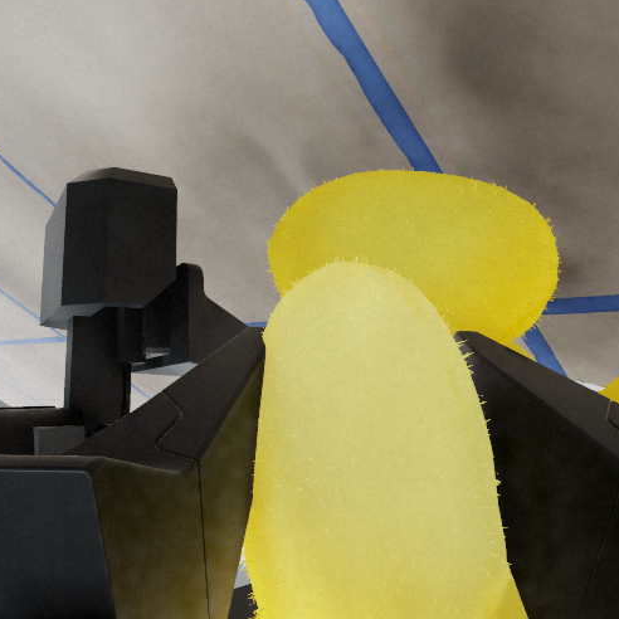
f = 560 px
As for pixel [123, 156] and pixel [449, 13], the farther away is pixel [123, 156].
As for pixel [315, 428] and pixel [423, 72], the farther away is pixel [423, 72].
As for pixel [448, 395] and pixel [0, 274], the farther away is pixel [0, 274].
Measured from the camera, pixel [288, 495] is 8.6 cm away.
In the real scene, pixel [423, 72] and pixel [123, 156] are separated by 16.2 cm, point to point.
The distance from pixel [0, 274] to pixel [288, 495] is 50.4 cm.
